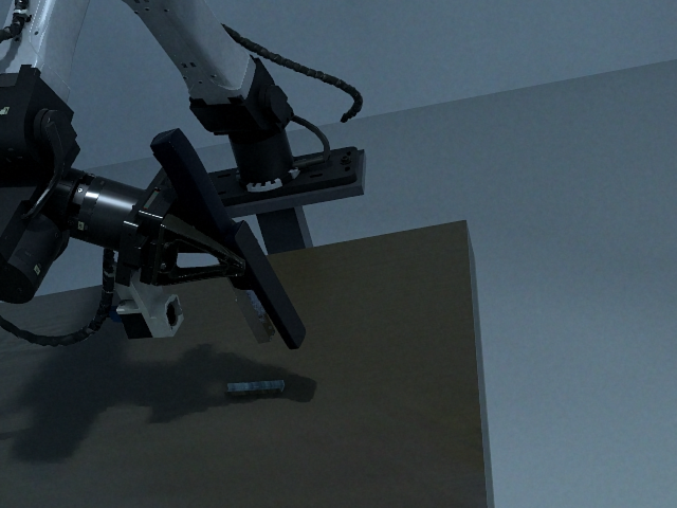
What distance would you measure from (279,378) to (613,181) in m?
1.781

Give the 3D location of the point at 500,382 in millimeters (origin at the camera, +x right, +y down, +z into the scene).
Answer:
(279, 221, 2486)

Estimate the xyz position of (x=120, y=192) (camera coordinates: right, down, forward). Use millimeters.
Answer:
(-183, -52, 1211)

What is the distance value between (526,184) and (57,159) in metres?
1.979

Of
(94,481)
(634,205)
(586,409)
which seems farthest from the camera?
(634,205)

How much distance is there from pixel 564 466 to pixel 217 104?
3.366 feet

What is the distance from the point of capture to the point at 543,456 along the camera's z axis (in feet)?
7.539

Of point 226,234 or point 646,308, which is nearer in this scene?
point 226,234

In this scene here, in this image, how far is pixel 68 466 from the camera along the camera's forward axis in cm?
128.2

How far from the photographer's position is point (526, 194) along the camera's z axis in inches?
118.44

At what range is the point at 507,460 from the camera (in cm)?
230.9

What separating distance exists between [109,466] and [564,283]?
156.6 centimetres

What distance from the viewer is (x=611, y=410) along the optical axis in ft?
7.732

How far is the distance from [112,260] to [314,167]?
40.2cm

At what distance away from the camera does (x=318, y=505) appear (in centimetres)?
116.0

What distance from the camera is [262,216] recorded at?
1.614 metres

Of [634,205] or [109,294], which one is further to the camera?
[634,205]

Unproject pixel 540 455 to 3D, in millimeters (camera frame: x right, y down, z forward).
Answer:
(321, 321, 2302)

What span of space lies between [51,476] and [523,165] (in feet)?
6.529

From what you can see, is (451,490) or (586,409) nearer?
(451,490)

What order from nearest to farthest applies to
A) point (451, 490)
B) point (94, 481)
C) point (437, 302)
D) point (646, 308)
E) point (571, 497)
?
point (451, 490)
point (94, 481)
point (437, 302)
point (571, 497)
point (646, 308)

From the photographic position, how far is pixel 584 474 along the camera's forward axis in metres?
2.240

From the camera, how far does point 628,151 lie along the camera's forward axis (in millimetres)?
3061
